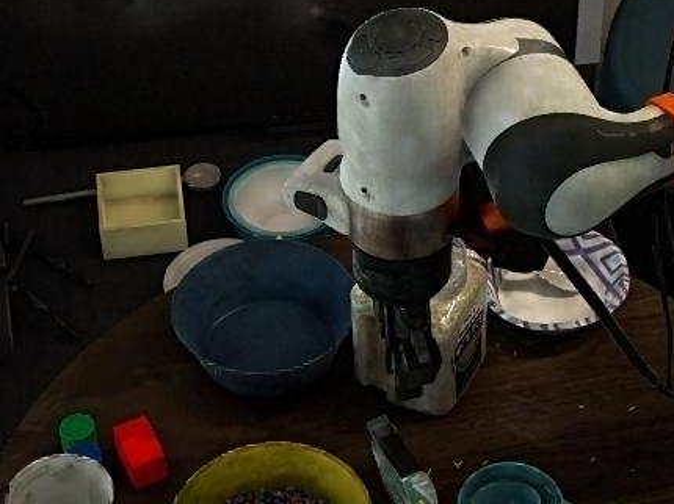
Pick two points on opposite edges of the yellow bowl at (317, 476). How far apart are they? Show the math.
True size ≈ 13.9 cm
Edges: (194, 472), (355, 472)
Size in the image = 355 - 194 = 161 px
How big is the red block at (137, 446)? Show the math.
True size ≈ 5.9 cm
Edges: (126, 422), (153, 481)
Size in the image = √((153 - 126)² + (481 - 422)²) = 65 px
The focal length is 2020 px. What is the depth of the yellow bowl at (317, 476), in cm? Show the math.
Depth = focal length × true size / size in the image = 2020 × 13.9 / 161 = 174.4 cm
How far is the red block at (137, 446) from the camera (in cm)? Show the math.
Depth = focal length × true size / size in the image = 2020 × 5.9 / 65 = 183.4 cm
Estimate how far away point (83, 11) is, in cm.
298.0
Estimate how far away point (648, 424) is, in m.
1.877
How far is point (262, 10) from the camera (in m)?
3.043
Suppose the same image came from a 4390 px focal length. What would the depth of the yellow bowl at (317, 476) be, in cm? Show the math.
Depth = focal length × true size / size in the image = 4390 × 13.9 / 161 = 379.0 cm
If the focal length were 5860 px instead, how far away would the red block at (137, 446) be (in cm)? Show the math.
Depth = focal length × true size / size in the image = 5860 × 5.9 / 65 = 531.9 cm
